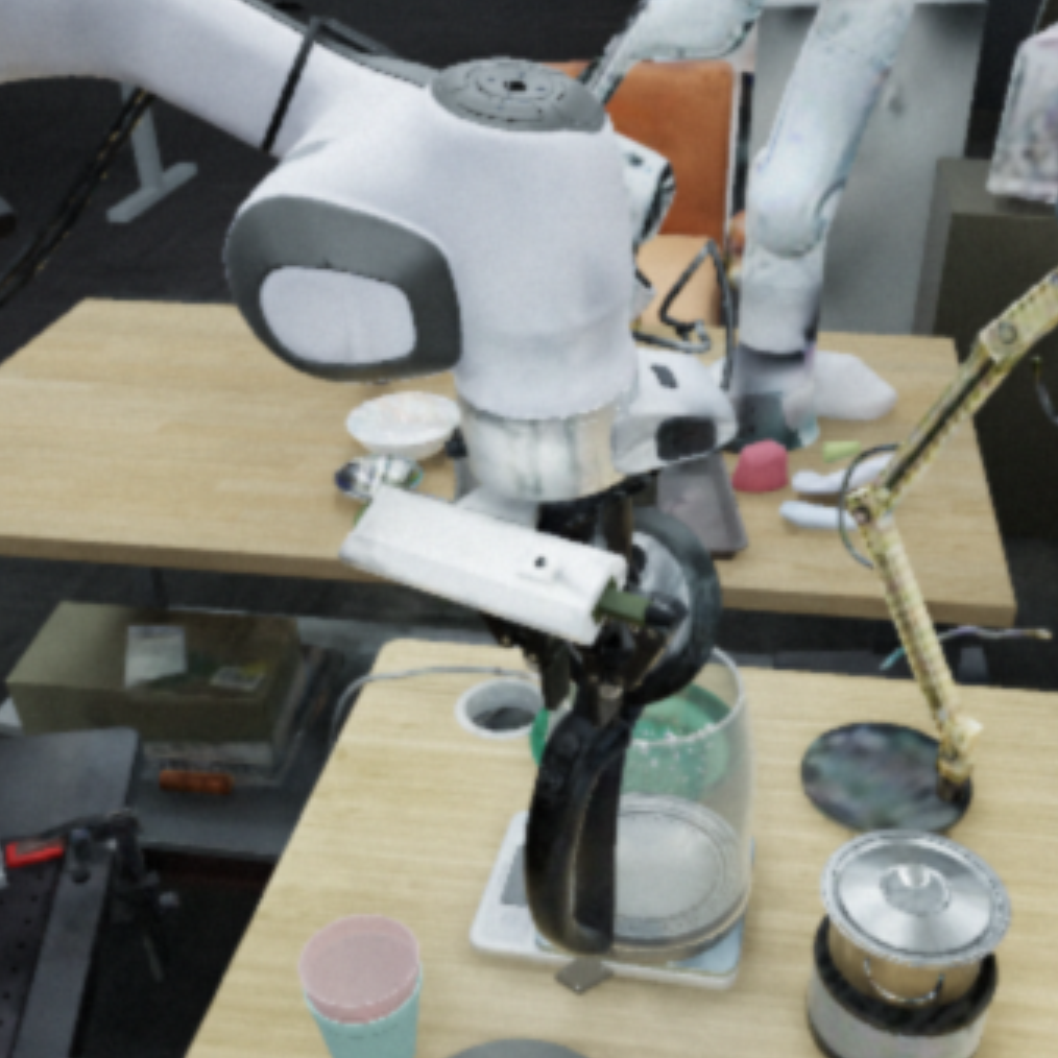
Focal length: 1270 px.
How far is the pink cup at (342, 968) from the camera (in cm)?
83.6
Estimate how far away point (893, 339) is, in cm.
214.4
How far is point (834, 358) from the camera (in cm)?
185.8
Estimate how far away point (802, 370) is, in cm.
176.7
